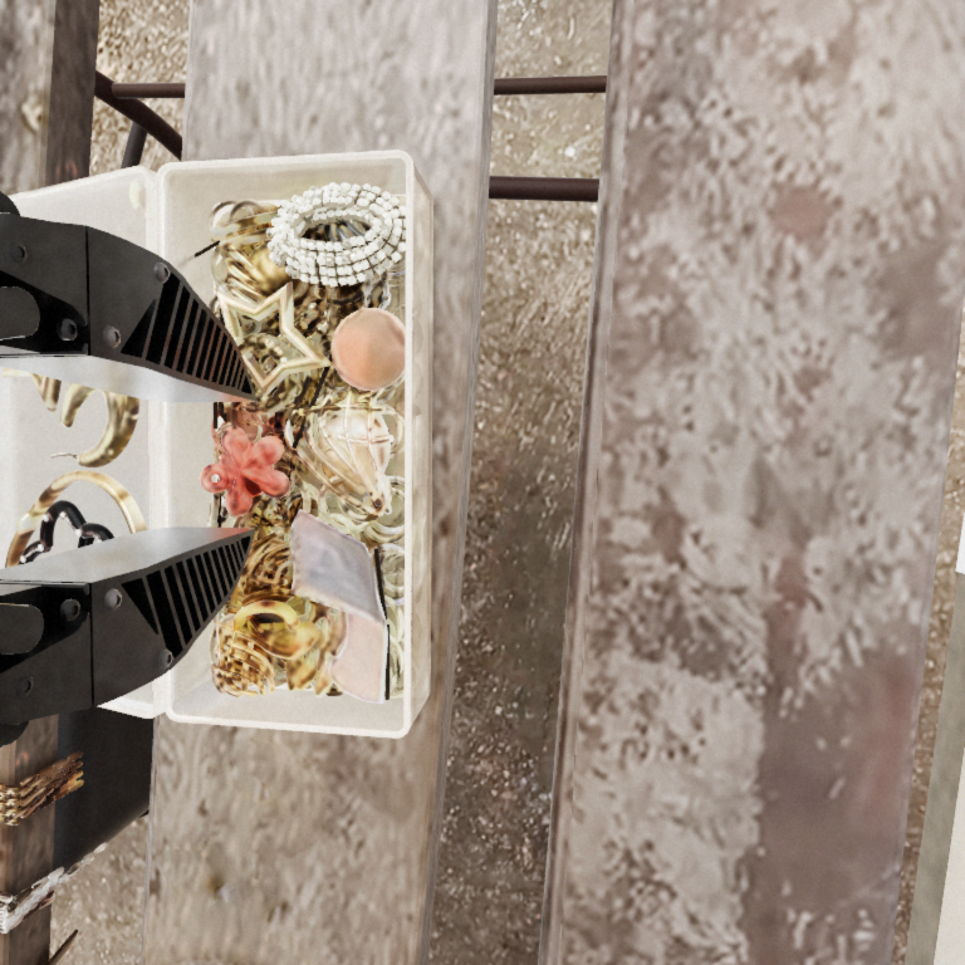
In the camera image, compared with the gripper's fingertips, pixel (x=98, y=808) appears lower.
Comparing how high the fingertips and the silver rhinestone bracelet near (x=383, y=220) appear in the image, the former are lower.
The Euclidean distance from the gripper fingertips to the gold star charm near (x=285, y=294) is 0.052 m.
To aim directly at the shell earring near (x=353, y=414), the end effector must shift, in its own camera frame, up.
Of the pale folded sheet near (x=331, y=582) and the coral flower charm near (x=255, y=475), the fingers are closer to the coral flower charm.
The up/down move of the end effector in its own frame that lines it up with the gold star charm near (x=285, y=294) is 0.048 m up.
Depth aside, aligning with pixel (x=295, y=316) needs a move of 0.013 m right and 0.044 m up.
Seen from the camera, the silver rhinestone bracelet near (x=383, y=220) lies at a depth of 0.179 m.
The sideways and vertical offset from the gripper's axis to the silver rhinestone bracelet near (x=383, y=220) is 0.046 m right and 0.065 m up.
